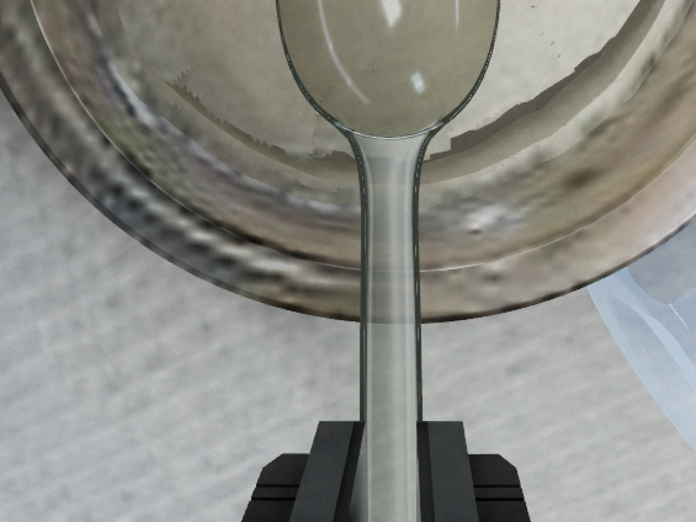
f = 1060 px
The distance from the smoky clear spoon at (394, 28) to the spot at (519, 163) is 5.8 centimeters.
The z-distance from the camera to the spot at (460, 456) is 13.9 centimeters.
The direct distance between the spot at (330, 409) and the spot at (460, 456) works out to 10.8 centimeters.
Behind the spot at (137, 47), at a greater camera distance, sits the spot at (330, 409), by 6.3 centimeters.
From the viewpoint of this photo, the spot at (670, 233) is 17.5 centimeters away.
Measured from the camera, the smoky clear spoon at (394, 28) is 14.3 centimeters away.
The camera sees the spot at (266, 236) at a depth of 18.4 centimeters.
